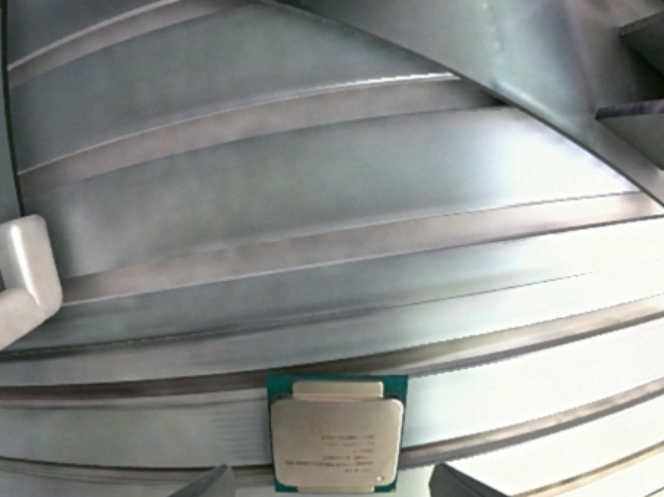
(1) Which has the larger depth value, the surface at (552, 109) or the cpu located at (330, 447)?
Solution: the cpu located at (330, 447)
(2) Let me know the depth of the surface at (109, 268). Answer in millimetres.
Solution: roughly 119 mm
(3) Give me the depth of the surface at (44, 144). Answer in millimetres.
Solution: roughly 110 mm
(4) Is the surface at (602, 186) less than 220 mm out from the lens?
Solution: yes
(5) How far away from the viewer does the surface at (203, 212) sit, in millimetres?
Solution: roughly 116 mm
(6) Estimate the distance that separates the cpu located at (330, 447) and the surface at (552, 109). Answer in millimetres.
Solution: roughly 128 mm
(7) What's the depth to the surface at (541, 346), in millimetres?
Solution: roughly 128 mm
